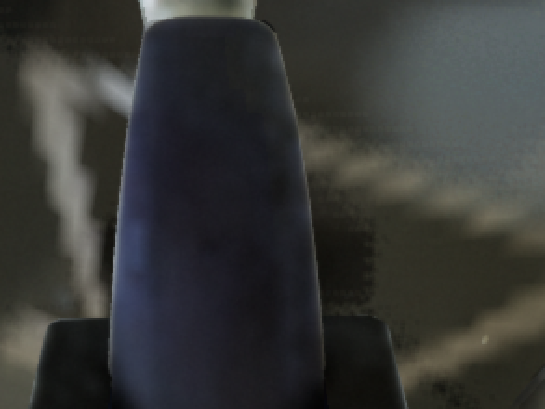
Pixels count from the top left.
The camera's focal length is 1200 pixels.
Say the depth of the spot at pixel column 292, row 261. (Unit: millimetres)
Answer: Along the camera's viewing axis, the spot at pixel column 292, row 261 is 102 millimetres out.
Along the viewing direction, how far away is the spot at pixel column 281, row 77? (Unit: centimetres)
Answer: From the viewpoint of this photo, the spot at pixel column 281, row 77 is 11.2 centimetres away.
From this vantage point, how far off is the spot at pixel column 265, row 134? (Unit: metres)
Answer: The camera sees the spot at pixel column 265, row 134 at a depth of 0.106 metres.
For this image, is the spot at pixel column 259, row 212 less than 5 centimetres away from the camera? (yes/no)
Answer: no
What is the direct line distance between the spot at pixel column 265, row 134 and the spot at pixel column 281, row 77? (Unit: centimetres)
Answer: Between the spot at pixel column 265, row 134 and the spot at pixel column 281, row 77, the distance is 0.9 centimetres.
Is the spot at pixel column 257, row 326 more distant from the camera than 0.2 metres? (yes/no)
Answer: no
